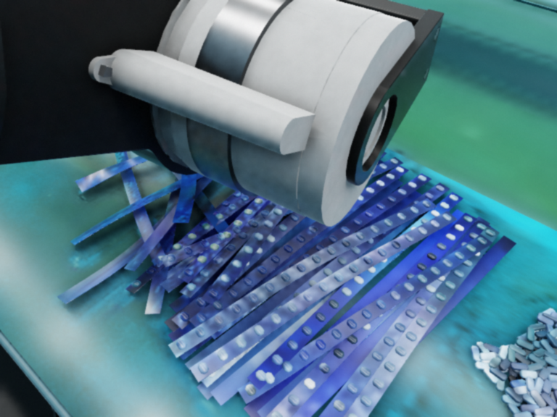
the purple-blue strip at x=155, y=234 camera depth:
27.5cm
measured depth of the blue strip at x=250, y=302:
24.2cm
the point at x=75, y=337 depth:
23.8cm
